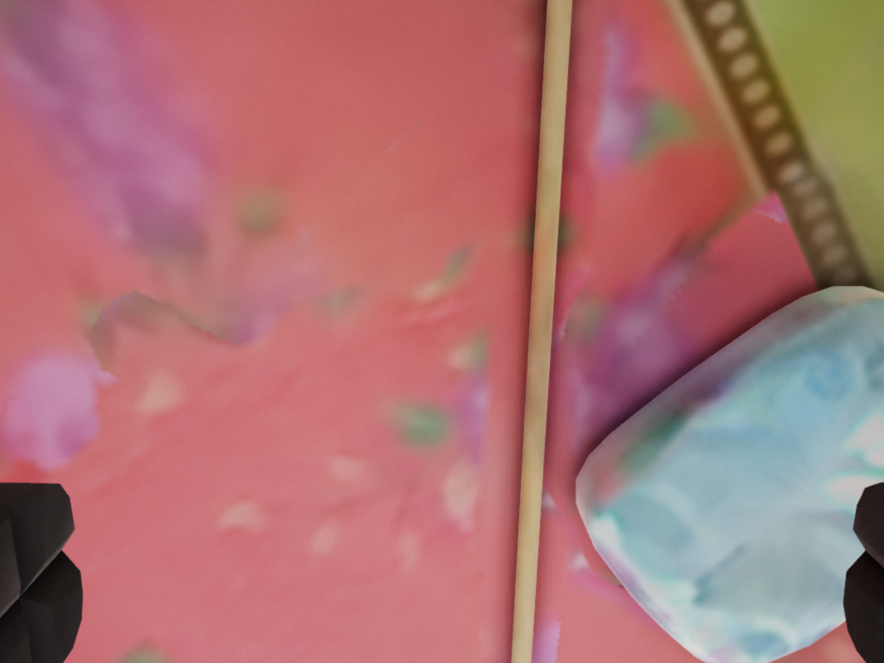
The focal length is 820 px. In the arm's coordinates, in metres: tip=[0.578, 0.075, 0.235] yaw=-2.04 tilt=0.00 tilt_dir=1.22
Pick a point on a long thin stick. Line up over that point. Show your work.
Long thin stick: pixel (528, 517)
Going straight down, the gripper lands at: (441, 247)
Offset right in the picture ~ 0.037 m
Offset up in the picture ~ -0.111 m
Picture right, in the arm's axes = (cos(yaw), sin(yaw)) = (cos(-2.04), sin(-2.04)) = (-0.452, -0.892)
Picture up, in the arm's axes = (-sin(yaw), cos(yaw)) = (0.892, -0.452)
Move = offset right * picture right + offset up * picture up = 0.037 * (-0.452, -0.892) + (-0.111) * (0.892, -0.452) = (-0.116, 0.017) m
New position = tip + move = (0.578, 0.075) + (-0.116, 0.017) = (0.462, 0.092) m
Distance to move = sqrt((-0.116)**2 + 0.017**2) = 0.117 m
Already lined up (within 0.02 m)? 0.117 >= 0.02, so no
